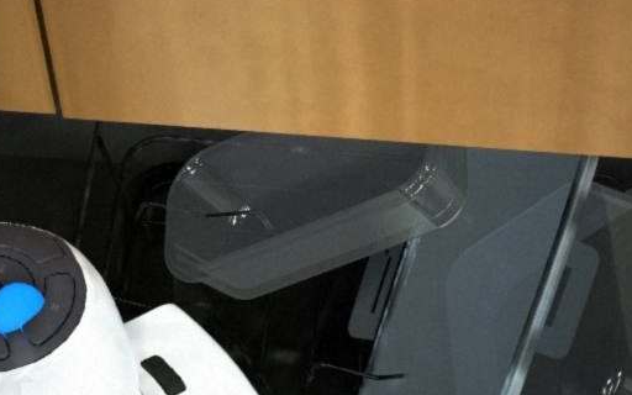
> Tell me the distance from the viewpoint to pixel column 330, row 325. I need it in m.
Pixel column 330, row 325 sits about 1.57 m away.
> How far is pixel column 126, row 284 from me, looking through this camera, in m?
It's 1.55 m away.
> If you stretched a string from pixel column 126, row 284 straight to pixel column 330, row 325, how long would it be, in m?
I'd say 0.12 m.
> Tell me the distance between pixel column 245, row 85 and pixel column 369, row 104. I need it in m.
About 0.05 m apart.
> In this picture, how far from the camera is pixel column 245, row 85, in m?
The camera is 1.02 m from pixel column 245, row 85.
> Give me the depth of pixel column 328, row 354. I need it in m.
1.56 m, roughly.
